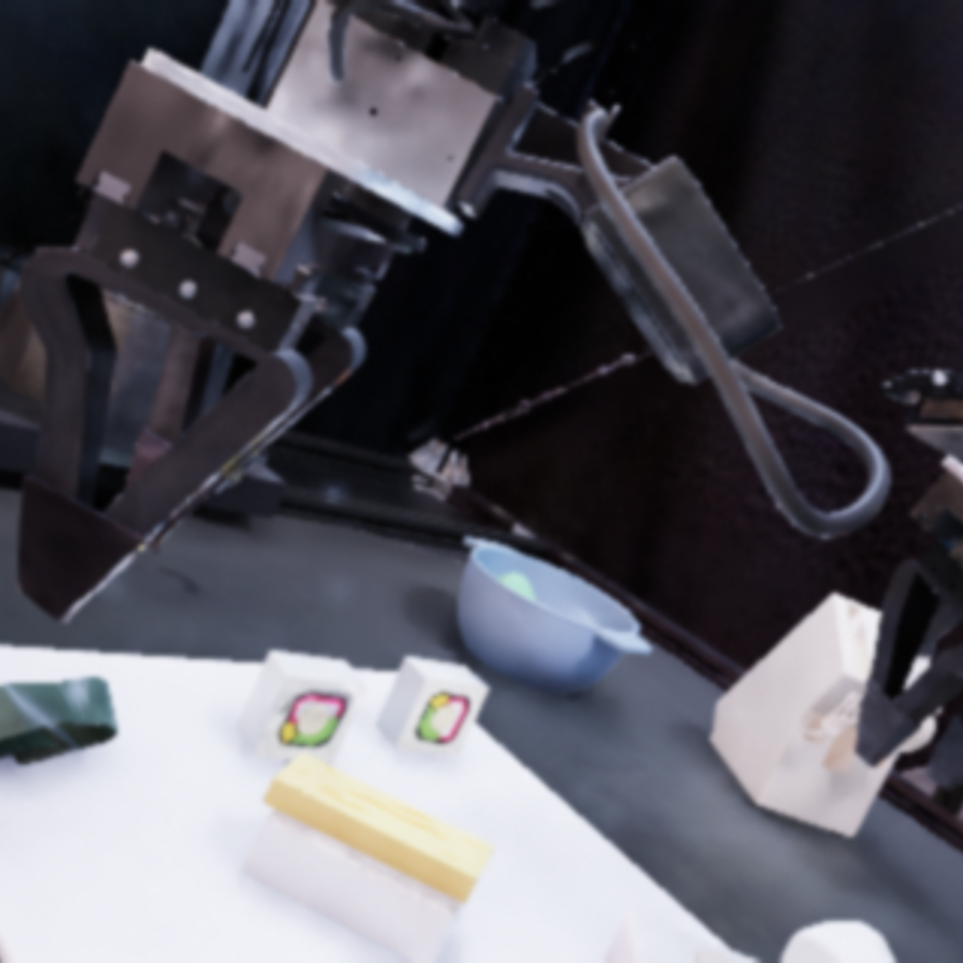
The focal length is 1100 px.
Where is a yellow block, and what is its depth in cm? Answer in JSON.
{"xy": [329, 826], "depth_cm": 36.1}
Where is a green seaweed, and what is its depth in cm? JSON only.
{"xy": [85, 720], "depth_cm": 36.6}
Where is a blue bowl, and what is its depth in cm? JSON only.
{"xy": [567, 648], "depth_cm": 66.2}
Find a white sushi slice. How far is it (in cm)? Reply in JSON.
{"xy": [413, 720], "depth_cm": 49.7}
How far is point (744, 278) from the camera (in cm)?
24.9
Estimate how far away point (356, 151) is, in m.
0.24
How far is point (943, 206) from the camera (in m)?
0.89
